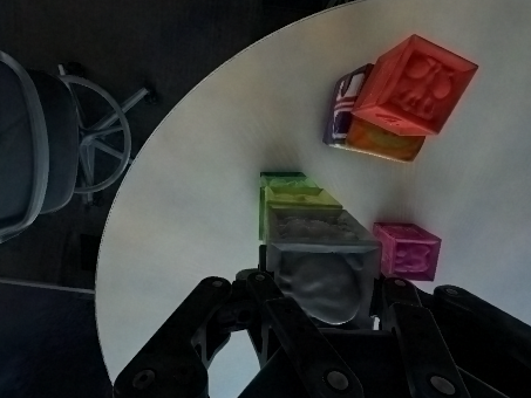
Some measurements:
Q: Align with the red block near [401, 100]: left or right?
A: right
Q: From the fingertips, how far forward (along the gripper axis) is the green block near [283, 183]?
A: 10.8 centimeters
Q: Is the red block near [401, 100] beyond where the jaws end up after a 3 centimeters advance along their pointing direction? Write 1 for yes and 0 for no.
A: 1
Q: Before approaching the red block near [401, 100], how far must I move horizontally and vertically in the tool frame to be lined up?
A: 7.5 centimeters right and 10.2 centimeters up
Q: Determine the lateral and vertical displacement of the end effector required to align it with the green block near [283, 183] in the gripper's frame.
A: 0.6 centimeters left and 2.8 centimeters up
